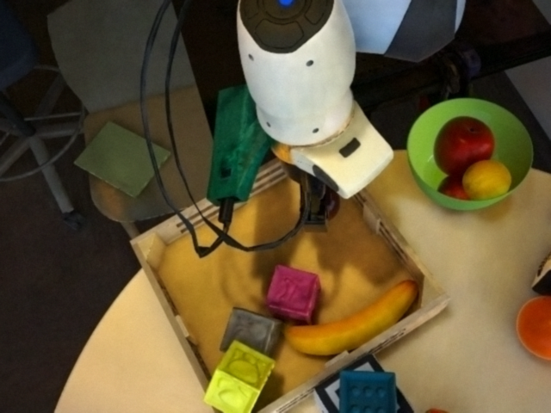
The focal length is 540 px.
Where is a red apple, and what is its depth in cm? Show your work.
Location: (454, 154)
Edges: (434, 160), (488, 127)
Span in the image = √((488 - 434)² + (160 - 127)²) = 63 px
Physical span ≈ 7.9 cm
Distance = focal length × physical span / span in the image = 540 × 7.9 / 63 = 67.7 cm
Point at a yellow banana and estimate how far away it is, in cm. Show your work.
Location: (388, 303)
Edges: (289, 342), (410, 304)
Span in the image = √((410 - 289)² + (342 - 304)²) = 127 px
Physical span ≈ 15.3 cm
Distance = focal length × physical span / span in the image = 540 × 15.3 / 127 = 65.1 cm
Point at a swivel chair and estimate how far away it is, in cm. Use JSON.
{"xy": [20, 61], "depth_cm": 156.1}
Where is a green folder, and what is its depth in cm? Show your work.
Location: (118, 153)
Edges: (106, 181), (134, 133)
Span in the image = √((134 - 106)² + (181 - 133)²) = 56 px
Physical span ≈ 17.2 cm
Distance = focal length × physical span / span in the image = 540 × 17.2 / 56 = 165.9 cm
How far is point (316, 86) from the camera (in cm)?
41.3
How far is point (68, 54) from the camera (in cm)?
148.1
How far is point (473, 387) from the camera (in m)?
0.631
